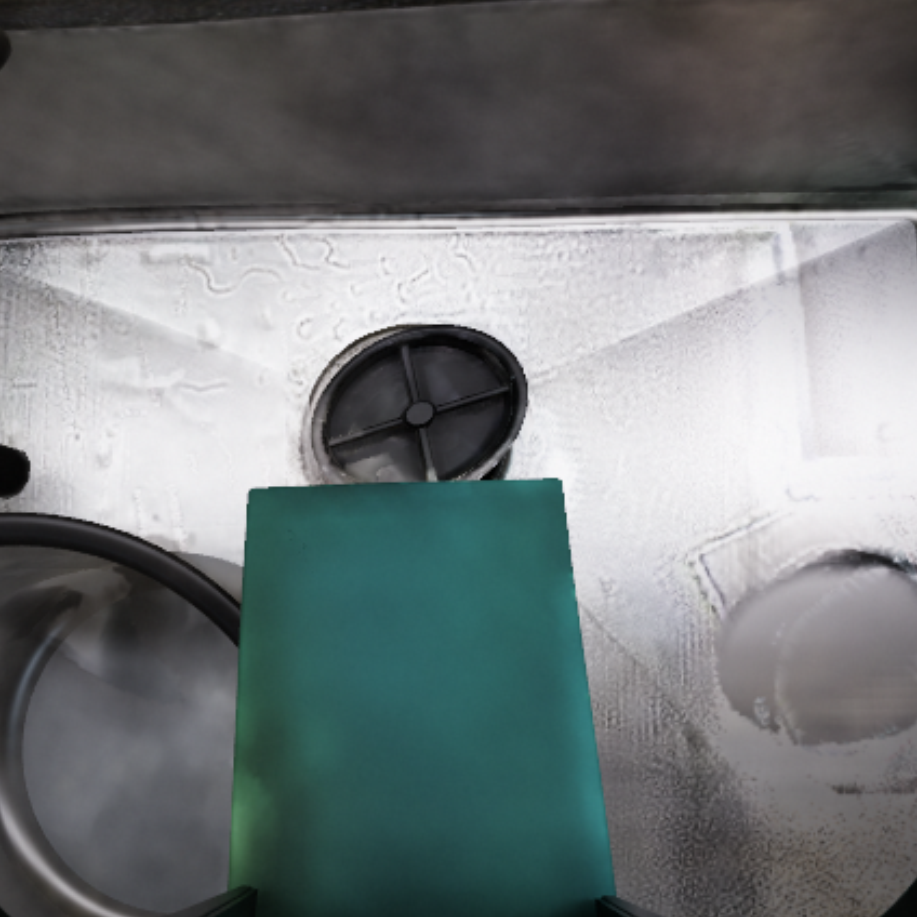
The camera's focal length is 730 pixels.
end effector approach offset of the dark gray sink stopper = 23.7 centimeters
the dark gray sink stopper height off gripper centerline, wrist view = Up 4.7 centimeters
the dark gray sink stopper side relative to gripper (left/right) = Left
